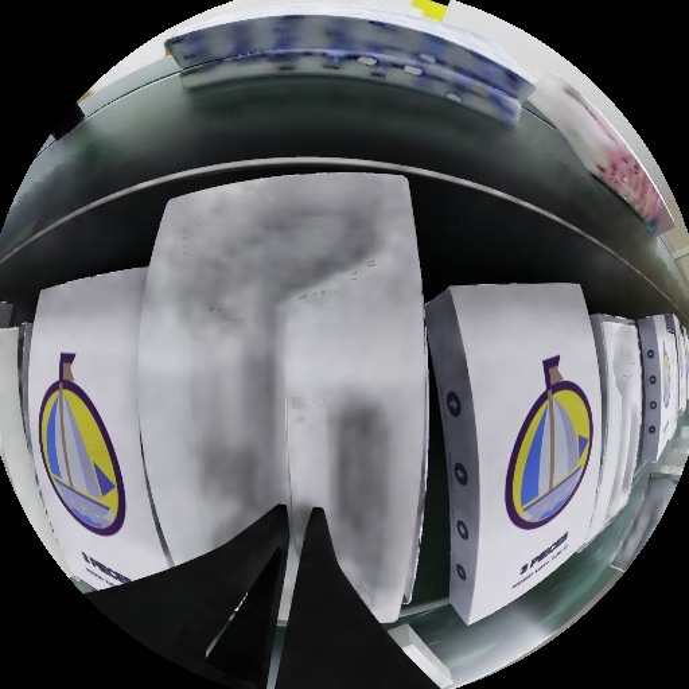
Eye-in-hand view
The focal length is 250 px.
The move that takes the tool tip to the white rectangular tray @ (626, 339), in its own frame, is 0.281 meters to the right, 0.057 meters up and 0.062 meters forward.
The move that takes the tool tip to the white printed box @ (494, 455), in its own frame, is 0.074 meters to the right, 0.014 meters up and 0.011 meters forward.
